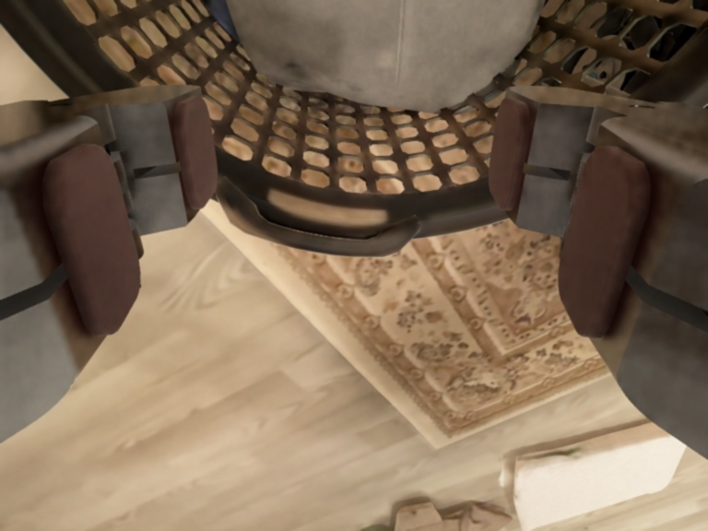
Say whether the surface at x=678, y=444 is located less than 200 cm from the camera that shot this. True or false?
True
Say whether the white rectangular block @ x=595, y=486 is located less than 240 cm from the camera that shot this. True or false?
True
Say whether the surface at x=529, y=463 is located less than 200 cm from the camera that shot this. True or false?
True
